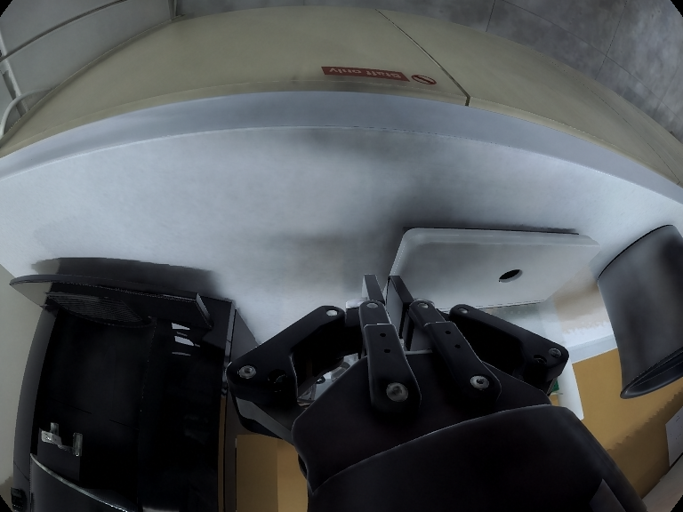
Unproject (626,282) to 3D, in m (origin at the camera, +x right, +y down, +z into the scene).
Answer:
(0.318, 0.029, 0.207)

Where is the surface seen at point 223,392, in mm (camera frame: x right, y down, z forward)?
(-101, 117, 213)

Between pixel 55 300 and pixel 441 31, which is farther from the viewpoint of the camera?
pixel 441 31

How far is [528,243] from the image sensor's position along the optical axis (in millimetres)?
159

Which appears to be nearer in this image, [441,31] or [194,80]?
[194,80]

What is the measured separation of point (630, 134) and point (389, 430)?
56.2cm

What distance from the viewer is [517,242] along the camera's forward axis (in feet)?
0.520

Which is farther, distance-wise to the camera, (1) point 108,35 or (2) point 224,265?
(1) point 108,35

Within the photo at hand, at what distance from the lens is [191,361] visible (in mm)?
210

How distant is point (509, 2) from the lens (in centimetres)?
55.4

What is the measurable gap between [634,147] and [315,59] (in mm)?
445

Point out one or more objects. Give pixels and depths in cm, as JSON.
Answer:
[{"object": "grey rectangular slab", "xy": [476, 284], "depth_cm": 19.9}, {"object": "container", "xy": [639, 387], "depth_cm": 20.3}, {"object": "light grey slab", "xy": [495, 236], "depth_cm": 16.0}]

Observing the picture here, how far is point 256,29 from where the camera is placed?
31.8 centimetres

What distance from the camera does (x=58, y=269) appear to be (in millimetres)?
212

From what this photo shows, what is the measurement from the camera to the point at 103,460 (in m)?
0.148

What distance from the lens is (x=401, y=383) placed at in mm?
73

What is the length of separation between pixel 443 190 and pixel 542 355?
10.5 cm

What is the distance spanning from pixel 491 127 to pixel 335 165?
3.73 inches
